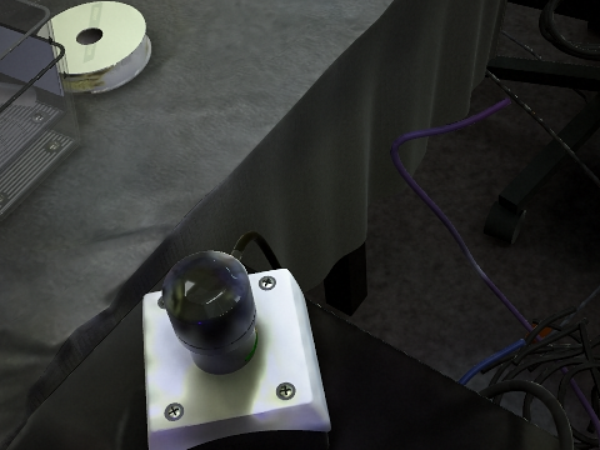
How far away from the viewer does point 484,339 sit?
123.0 cm

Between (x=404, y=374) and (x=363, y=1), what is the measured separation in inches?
12.32

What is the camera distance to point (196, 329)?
315mm

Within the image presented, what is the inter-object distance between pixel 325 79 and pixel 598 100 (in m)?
0.934

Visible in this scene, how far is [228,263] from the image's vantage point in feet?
1.066

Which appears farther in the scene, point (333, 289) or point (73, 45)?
point (333, 289)

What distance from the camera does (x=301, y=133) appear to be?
0.567 m

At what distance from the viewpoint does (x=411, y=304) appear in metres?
1.281

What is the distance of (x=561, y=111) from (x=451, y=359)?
0.580 meters

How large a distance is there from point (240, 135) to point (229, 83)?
5.4 centimetres

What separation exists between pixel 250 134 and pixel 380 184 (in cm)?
27.6

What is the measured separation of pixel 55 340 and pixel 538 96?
51.29 inches

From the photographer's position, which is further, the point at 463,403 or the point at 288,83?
the point at 288,83

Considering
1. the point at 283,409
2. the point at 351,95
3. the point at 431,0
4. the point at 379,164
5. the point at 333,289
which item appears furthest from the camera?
the point at 333,289

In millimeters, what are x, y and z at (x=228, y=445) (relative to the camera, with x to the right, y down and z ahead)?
(-32, 99, 358)

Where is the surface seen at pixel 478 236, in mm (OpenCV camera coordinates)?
(298, 20, 1354)

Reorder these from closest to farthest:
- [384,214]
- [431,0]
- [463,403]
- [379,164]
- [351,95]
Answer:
[463,403]
[351,95]
[431,0]
[379,164]
[384,214]

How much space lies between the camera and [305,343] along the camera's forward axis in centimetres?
36.1

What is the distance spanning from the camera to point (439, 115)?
835 mm

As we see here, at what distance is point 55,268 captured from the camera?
465 mm

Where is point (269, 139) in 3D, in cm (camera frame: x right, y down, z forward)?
(-2.0, -5.6, 52.4)

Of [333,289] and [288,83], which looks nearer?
[288,83]

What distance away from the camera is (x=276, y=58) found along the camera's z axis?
0.570 metres
